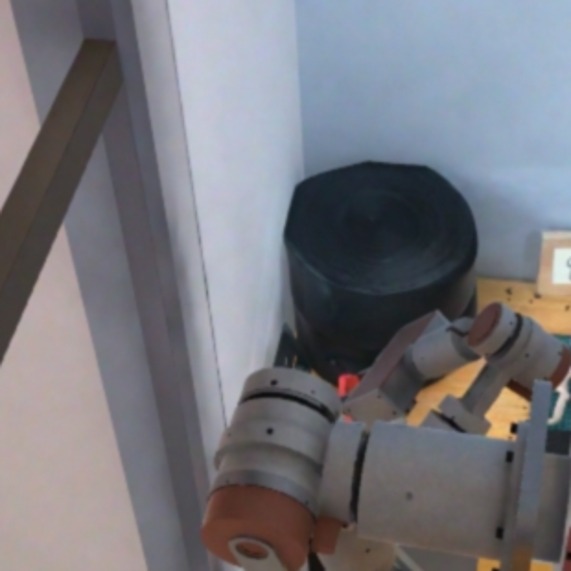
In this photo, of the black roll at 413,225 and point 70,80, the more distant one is the black roll at 413,225.
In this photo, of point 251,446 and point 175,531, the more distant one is point 175,531.
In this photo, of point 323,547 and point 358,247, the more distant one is point 358,247.
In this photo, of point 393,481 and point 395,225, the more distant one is point 395,225.
